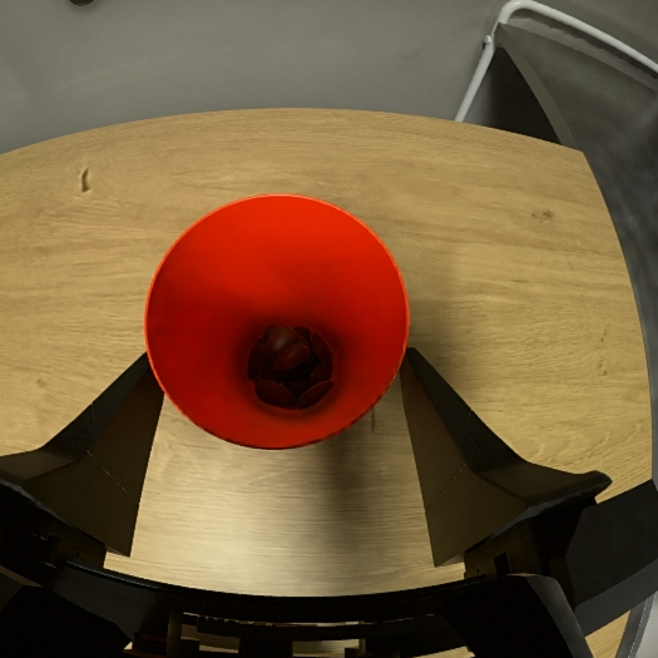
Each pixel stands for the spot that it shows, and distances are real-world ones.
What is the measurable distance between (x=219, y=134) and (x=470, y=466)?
1.036 ft

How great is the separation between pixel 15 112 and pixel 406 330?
0.99m

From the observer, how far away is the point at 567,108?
0.34 metres

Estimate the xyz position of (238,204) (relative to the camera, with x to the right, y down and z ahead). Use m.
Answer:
(-0.030, -0.042, 0.110)

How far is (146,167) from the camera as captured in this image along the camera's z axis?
0.26m

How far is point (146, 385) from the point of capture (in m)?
0.10

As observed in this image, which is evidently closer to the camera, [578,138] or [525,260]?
[525,260]

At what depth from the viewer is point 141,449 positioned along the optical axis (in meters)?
0.10

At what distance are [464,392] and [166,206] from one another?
0.27m

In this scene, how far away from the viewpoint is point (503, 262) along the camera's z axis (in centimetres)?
25.6

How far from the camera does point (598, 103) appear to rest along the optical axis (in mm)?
359

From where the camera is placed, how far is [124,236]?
0.794 ft

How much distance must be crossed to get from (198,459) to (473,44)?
0.79m

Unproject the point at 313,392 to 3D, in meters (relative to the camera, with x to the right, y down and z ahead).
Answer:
(-0.008, 0.034, 0.182)

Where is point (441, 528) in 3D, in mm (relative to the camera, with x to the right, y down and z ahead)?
(34, 60, 90)

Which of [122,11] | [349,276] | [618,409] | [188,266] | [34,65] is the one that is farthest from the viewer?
[34,65]

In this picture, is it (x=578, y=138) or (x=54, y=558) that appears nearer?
(x=54, y=558)

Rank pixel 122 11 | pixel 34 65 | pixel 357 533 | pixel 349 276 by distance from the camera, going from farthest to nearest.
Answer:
pixel 34 65 → pixel 122 11 → pixel 357 533 → pixel 349 276

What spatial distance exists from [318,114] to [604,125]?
436 mm

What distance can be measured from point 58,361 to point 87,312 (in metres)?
0.05

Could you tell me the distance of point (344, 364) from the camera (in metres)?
0.19

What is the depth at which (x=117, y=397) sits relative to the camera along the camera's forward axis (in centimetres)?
8.9

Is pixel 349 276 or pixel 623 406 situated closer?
pixel 349 276
